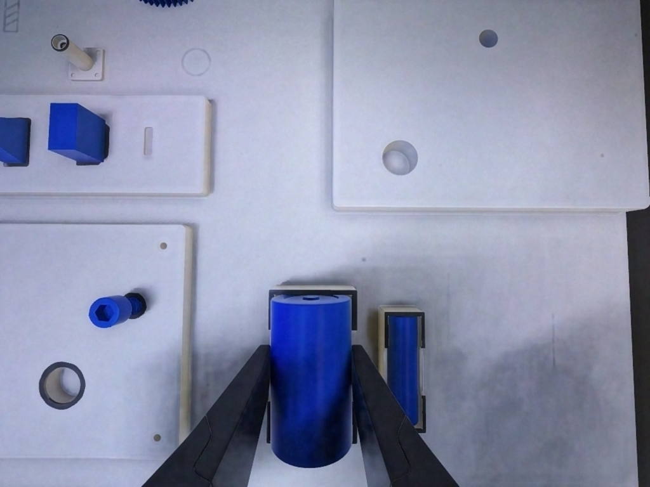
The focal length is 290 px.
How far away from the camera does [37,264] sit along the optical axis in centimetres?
13.9

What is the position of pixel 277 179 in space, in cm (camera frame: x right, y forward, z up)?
(-2.5, 15.0, 3.3)

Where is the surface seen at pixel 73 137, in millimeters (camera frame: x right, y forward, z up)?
(-110, 125, 46)

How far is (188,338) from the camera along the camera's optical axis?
143mm

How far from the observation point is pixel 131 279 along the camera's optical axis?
138mm

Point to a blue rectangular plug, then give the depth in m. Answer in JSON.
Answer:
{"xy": [69, 136], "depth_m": 0.125}

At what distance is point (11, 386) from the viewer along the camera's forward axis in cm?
13.6

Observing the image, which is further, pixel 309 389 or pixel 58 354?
pixel 58 354

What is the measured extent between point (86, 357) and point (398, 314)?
14.9 cm

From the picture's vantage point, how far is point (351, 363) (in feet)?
0.38

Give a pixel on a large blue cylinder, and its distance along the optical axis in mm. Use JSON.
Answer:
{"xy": [305, 352], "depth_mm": 103}

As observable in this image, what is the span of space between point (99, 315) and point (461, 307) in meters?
0.17

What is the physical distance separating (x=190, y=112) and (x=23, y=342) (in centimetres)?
13.6

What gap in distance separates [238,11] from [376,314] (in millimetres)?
177

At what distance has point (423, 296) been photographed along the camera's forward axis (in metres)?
0.15

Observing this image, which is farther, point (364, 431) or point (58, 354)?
point (58, 354)

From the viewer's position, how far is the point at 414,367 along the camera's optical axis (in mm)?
132

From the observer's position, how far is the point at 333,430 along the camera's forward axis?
0.340 feet
